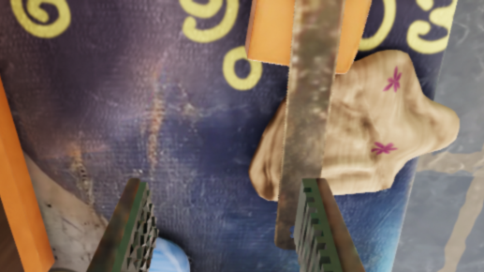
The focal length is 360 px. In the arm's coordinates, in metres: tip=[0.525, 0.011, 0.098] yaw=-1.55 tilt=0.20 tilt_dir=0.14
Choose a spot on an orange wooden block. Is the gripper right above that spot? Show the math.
Orange wooden block: pixel (269, 15)
Where the gripper would land: (235, 93)
Offset right in the image ≈ 0.017 m
Offset up in the image ≈ 0.050 m
Image right, in the arm's axes = (cos(yaw), sin(yaw)) = (cos(-1.55), sin(-1.55)) = (0.021, -1.000)
Image up, in the arm's axes = (-sin(yaw), cos(yaw)) = (1.000, 0.021)
Move = offset right × image right + offset up × image up = 0.017 × (0.021, -1.000) + 0.050 × (1.000, 0.021) = (0.050, -0.016) m
Target = tip + move = (0.525, 0.011) + (0.050, -0.016) = (0.575, -0.005) m
Distance to move = √(0.050² + (-0.016)²) = 0.052 m
Lined up (within 0.02 m)? 0.052 ≥ 0.02, so no
